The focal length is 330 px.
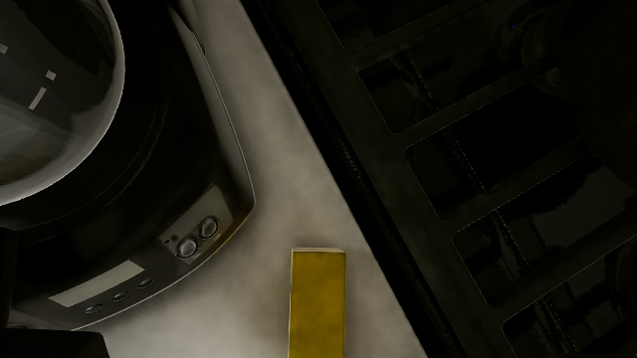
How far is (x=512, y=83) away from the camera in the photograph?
18.2cm

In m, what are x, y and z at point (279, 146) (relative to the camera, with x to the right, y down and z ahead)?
(-0.024, -0.020, 0.202)

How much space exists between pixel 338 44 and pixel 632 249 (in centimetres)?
26.4

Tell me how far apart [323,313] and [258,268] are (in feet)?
0.158

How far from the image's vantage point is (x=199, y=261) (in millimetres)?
173

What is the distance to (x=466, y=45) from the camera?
257 millimetres

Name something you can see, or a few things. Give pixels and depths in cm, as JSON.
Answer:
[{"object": "yellow block", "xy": [327, 314], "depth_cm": 16.7}]

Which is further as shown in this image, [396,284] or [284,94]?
[396,284]

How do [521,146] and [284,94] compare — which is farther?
[521,146]

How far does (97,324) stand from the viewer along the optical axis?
181mm

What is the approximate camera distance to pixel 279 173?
0.200 m

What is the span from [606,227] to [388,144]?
0.437 feet

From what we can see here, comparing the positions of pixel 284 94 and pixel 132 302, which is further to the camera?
pixel 284 94

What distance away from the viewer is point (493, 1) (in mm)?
192

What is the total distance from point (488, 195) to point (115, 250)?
18.0 centimetres

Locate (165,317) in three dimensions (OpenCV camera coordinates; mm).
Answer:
(-85, 77, 185)

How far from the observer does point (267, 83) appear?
205 mm

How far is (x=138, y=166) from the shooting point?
148 millimetres
